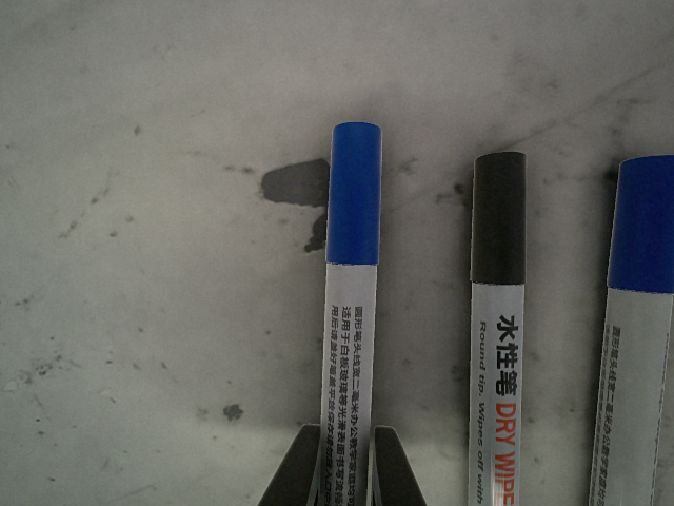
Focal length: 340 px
- the white pen at (499, 382) camera distance: 0.088m.
- further back: the black pen cap at (504, 210) or the point at (147, 273): The point at (147, 273).
- the point at (630, 490) camera depth: 0.087m.
- dist the white pen at (499, 382) to the point at (291, 230): 0.072m.
- the point at (178, 390) depth: 0.110m.
- line length the point at (178, 390) to the black pen cap at (504, 210): 0.112m.
- the point at (288, 486) vs the point at (291, 230) closest: The point at (288, 486).
